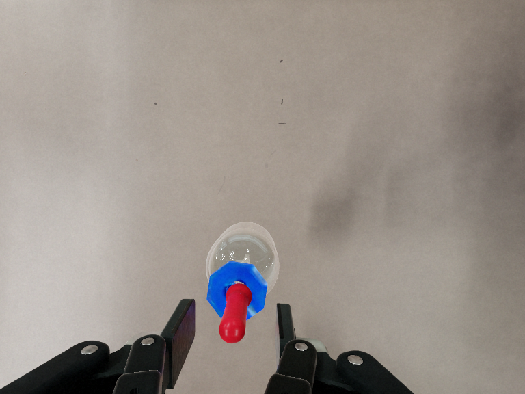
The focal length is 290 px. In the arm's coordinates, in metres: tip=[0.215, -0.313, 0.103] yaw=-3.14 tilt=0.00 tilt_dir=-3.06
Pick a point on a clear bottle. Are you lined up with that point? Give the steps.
Clear bottle: pixel (259, 266)
Going straight down, the gripper lands at: (240, 293)
Offset right in the image ≈ 0.011 m
Offset up in the image ≈ 0.011 m
Image right, in the arm's axes = (cos(yaw), sin(yaw)) = (cos(-3.14), sin(-3.14)) = (-1.000, -0.002)
Image up, in the arm's axes = (-sin(yaw), cos(yaw)) = (0.002, -1.000)
Move = offset right × image right + offset up × image up = 0.011 × (-1.000, -0.002) + 0.011 × (0.002, -1.000) = (-0.011, -0.011) m
New position = tip + move = (0.215, -0.313) + (-0.011, -0.011) = (0.204, -0.324) m
Length of the move = √((-0.011)² + (-0.011)²) = 0.016 m
Lined up (within 0.02 m)? 0.016 < 0.02, so yes
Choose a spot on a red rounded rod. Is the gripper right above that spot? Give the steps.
Red rounded rod: pixel (240, 297)
Going straight down, the gripper lands at: (240, 293)
Offset right in the image ≈ 0.002 m
Offset up in the image ≈ 0.008 m
Image right, in the arm's axes = (cos(yaw), sin(yaw)) = (cos(-3.14), sin(-3.14)) = (-1.000, -0.002)
Image up, in the arm's axes = (-sin(yaw), cos(yaw)) = (0.002, -1.000)
Move = offset right × image right + offset up × image up = 0.002 × (-1.000, -0.002) + 0.008 × (0.002, -1.000) = (-0.002, -0.008) m
New position = tip + move = (0.215, -0.313) + (-0.002, -0.008) = (0.213, -0.321) m
Length of the move = √((-0.002)² + (-0.008)²) = 0.008 m
Lined up (within 0.02 m)? 0.008 < 0.02, so yes
